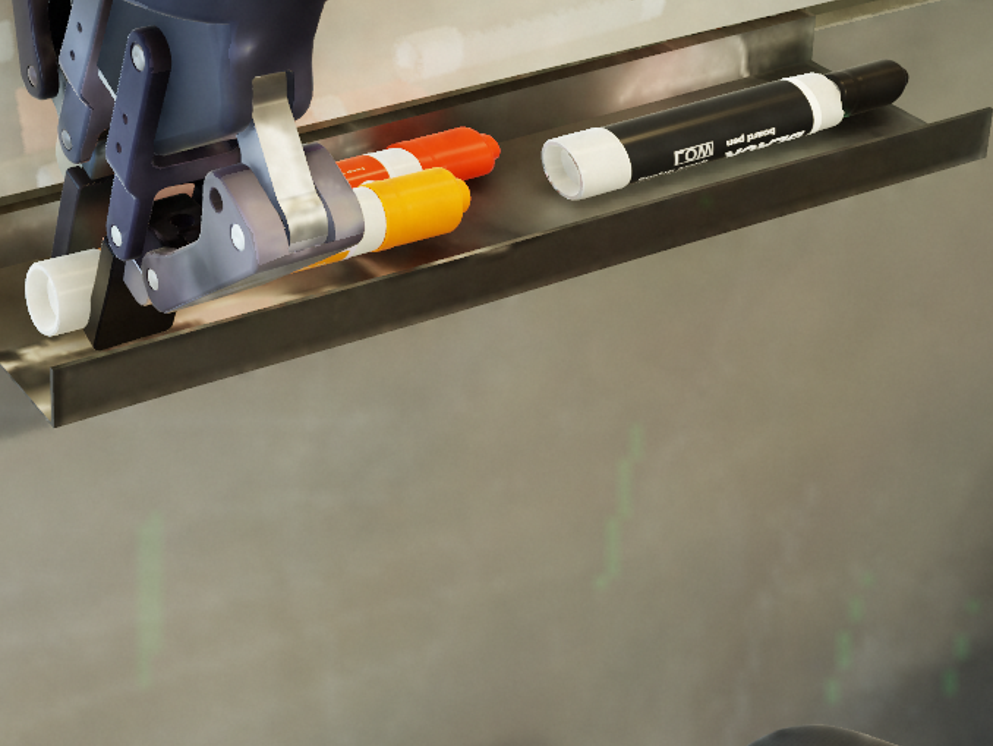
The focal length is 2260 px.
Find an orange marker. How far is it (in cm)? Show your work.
Location: (49, 293)
Opposite edges: (59, 256), (76, 329)
Size in pixels = √((76 - 59)² + (329 - 256)²) = 75 px
True size ≈ 1.8 cm
Depth = focal length · true size / size in pixels = 2260 · 1.8 / 75 = 54.2 cm
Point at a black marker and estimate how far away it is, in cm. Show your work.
Location: (709, 126)
Opposite edges: (685, 105), (700, 163)
Size in pixels = √((700 - 685)² + (163 - 105)²) = 60 px
True size ≈ 1.7 cm
Depth = focal length · true size / size in pixels = 2260 · 1.7 / 60 = 64.0 cm
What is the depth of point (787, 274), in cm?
76.1
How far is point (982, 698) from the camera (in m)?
0.959
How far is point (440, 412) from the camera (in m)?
0.705
